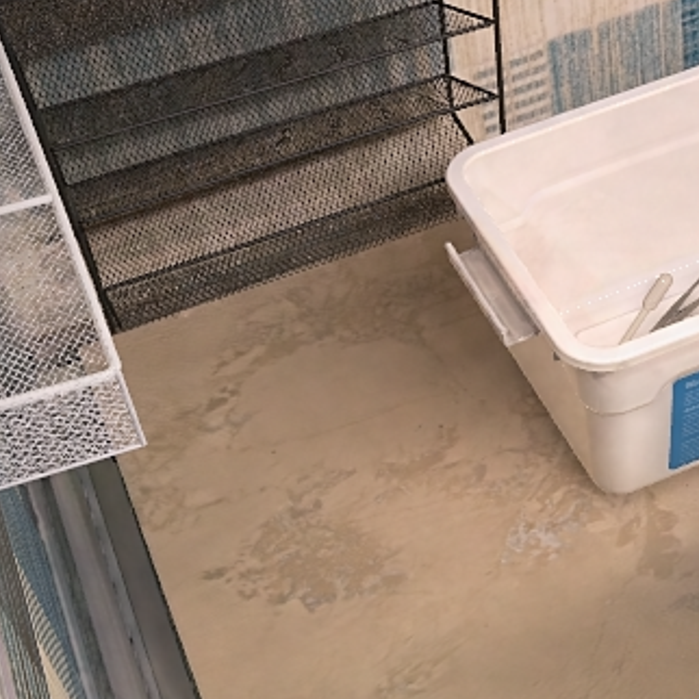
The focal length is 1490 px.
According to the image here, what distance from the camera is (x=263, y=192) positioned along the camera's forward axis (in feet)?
4.104

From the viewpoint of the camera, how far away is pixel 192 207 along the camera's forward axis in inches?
48.66

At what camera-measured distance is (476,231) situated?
996mm

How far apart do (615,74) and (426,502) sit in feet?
1.518

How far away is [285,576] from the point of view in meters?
1.034

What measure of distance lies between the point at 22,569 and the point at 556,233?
45.3 centimetres

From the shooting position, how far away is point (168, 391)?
1176 millimetres

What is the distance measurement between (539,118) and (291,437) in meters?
0.384

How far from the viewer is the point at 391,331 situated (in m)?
1.184

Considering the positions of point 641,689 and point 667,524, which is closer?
point 641,689

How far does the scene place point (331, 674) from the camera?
3.192 ft

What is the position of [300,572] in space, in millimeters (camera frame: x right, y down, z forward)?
(-34, 154, 1034)

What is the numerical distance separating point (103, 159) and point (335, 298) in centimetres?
21.2

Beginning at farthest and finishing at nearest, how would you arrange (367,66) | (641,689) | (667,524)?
(367,66), (667,524), (641,689)

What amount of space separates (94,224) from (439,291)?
0.922 feet

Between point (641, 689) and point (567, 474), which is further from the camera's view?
point (567, 474)

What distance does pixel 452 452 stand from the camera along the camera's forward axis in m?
1.087

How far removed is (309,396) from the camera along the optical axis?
1149 mm

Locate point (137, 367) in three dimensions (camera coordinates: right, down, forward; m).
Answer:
(-0.167, 0.015, 1.200)

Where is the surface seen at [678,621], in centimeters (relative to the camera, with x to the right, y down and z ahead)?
(21.4, 17.8, 95.6)

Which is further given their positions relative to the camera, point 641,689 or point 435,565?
point 435,565

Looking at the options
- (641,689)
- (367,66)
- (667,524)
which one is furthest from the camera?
(367,66)

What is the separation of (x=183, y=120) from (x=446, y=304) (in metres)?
0.252
